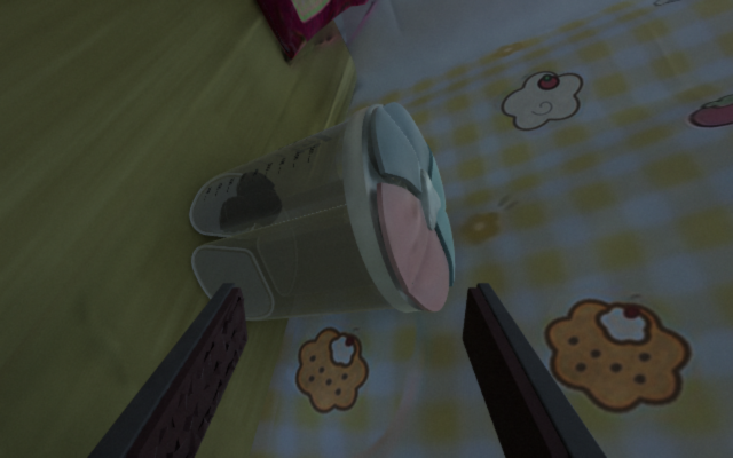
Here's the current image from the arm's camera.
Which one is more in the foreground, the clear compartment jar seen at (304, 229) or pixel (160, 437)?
pixel (160, 437)
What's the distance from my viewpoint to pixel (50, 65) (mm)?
198 mm
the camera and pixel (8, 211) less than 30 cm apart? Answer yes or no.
yes
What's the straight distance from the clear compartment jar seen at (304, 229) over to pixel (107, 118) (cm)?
13.6 cm
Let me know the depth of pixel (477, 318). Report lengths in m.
0.101 m
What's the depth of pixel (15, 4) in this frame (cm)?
18.9 cm
